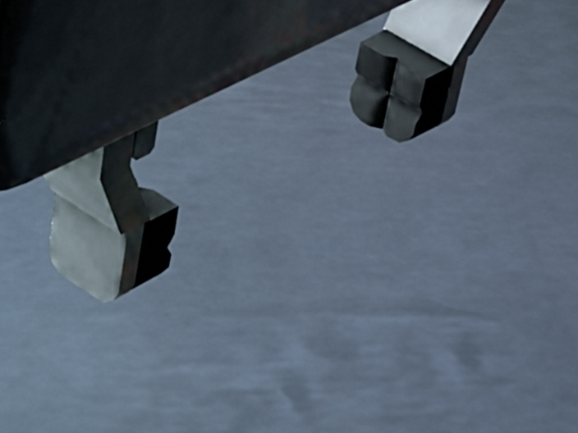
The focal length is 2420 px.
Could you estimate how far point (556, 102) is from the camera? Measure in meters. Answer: 0.832
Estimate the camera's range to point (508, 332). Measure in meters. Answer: 0.697
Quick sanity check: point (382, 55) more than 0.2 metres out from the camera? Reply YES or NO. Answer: YES
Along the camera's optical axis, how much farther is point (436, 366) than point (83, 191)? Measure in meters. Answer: 0.253
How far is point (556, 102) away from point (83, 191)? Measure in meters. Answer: 0.426
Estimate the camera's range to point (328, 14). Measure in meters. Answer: 0.432
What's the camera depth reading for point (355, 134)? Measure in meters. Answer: 0.806
